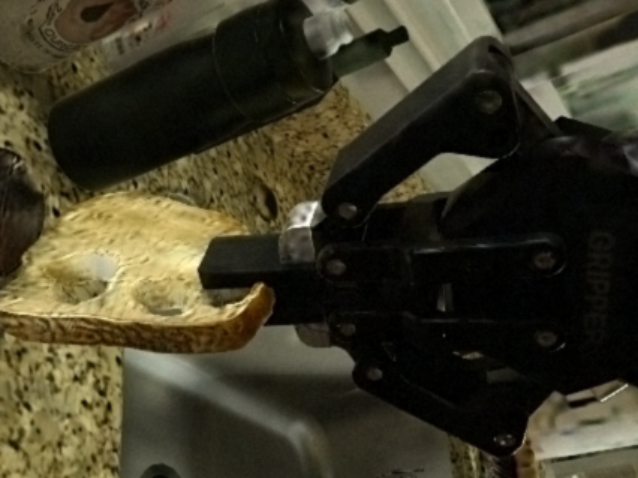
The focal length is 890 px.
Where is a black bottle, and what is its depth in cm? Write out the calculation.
Pixel: (144, 111)
Opposite edges: (146, 55), (189, 154)
Size in pixels = √((189 − 146)² + (154 − 55)²) = 108 px
True size ≈ 7.0 cm
Distance = focal length × true size / size in pixels = 890 × 7.0 / 108 = 57.7 cm
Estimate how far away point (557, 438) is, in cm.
144.9
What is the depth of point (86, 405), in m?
0.60
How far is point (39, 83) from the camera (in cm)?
64.7
